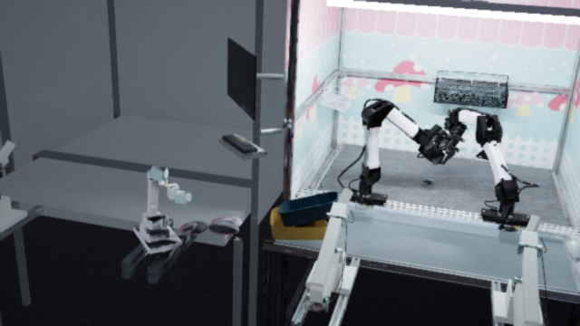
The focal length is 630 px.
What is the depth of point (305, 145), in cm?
294.6
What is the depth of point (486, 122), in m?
2.75
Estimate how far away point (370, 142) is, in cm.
270.5
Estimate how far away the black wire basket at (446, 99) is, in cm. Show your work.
Real size ≈ 35.6 cm
Edge pixels: (435, 88), (508, 95)
Size in the image = √((508 − 435)² + (95 − 88)²) = 73 px
Depth = focal length × real size ÷ size in the image = 630 × 35.6 ÷ 73 = 307.2 cm
